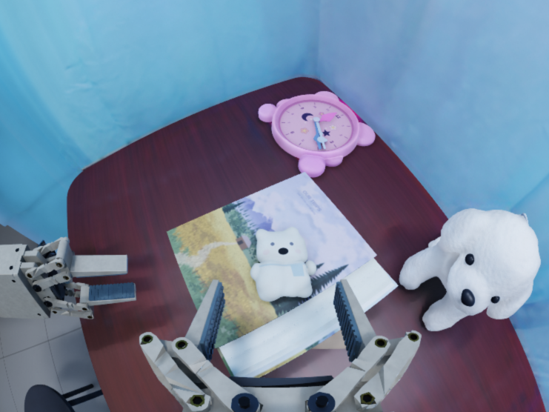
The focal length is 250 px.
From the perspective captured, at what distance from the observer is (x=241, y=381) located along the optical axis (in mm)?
89

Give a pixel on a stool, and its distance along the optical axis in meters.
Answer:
[72, 402], 0.461 meters

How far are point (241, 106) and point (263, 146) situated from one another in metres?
0.128

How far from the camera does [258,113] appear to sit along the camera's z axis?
492 mm

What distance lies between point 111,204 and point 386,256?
1.555 ft

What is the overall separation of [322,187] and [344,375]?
337 mm

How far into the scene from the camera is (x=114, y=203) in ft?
1.314

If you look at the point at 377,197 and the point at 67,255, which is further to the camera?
the point at 377,197

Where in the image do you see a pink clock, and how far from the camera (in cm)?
[309,132], 44.9 cm

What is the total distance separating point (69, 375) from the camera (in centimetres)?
78.9

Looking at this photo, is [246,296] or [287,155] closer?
[246,296]

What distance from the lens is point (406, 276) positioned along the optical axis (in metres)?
0.305

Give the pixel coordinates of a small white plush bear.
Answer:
(281, 258)

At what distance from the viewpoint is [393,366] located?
0.087 metres

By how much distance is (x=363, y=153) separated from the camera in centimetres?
43.7

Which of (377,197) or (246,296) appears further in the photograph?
(377,197)

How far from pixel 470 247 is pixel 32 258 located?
1.391 ft

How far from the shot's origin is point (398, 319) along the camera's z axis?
30.1 centimetres

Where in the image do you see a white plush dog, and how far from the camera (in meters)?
(463, 254), 0.201 meters

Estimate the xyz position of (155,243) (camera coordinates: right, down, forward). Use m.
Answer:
(-0.186, 0.059, 0.364)

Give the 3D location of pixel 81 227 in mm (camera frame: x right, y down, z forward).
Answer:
(-361, 41, 378)
